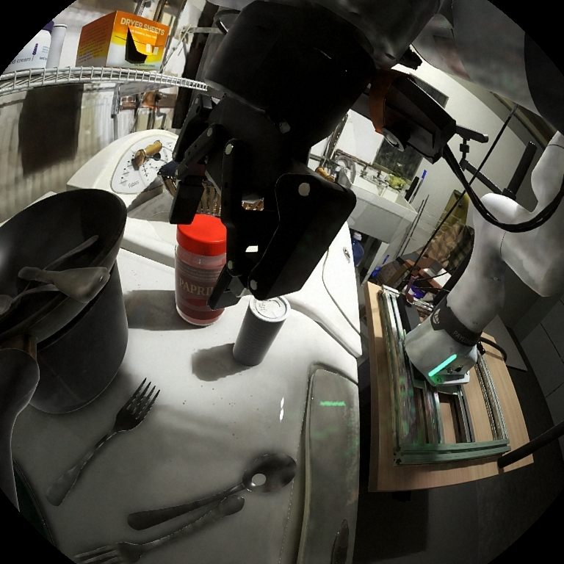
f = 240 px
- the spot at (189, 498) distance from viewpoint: 14.3 cm.
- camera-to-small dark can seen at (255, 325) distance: 22.6 cm.
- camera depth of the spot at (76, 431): 14.2 cm.
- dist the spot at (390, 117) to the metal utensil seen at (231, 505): 33.4 cm.
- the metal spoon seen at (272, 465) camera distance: 18.6 cm.
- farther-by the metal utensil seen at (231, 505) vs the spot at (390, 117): 2.5 cm.
